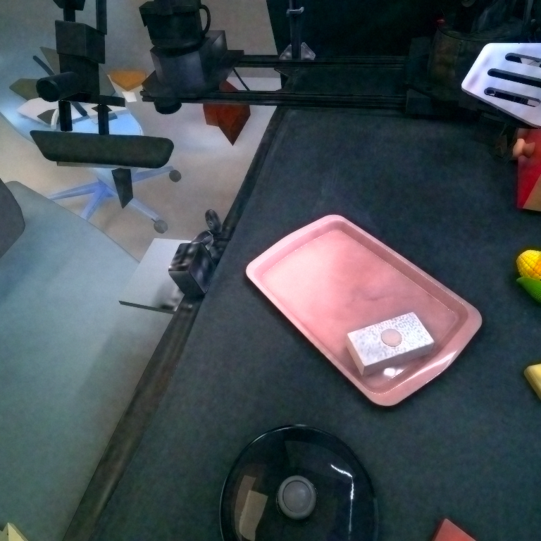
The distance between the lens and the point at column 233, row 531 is 277 mm.
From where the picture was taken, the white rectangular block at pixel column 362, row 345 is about 353 mm away.
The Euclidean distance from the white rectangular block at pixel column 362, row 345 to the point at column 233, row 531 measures 180 mm.
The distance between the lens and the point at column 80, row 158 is 818 mm.
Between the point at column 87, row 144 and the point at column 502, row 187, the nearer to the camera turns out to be the point at column 502, row 187.
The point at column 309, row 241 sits 476 mm from the camera.
